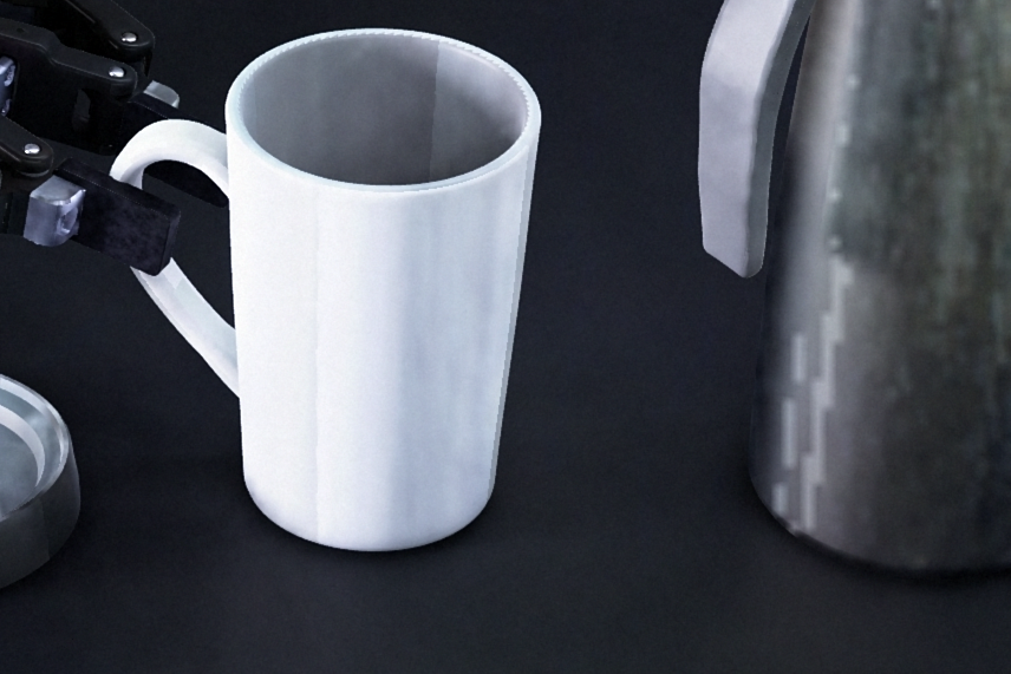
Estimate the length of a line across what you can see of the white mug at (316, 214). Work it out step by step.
Real span ≈ 14.0 cm
Edges: (279, 524), (339, 30)
Span in pixels = √((339 - 279)² + (524 - 30)²) = 498 px
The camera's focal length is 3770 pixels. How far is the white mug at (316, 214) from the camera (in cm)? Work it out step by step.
Distance = focal length × real span / span in pixels = 3770 × 14.0 / 498 = 106.0 cm
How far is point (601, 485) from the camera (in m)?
1.088
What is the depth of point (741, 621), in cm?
103.7
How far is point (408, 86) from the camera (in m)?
1.061
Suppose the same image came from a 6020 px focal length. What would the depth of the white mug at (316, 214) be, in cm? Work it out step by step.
Distance = focal length × real span / span in pixels = 6020 × 14.0 / 498 = 169.2 cm
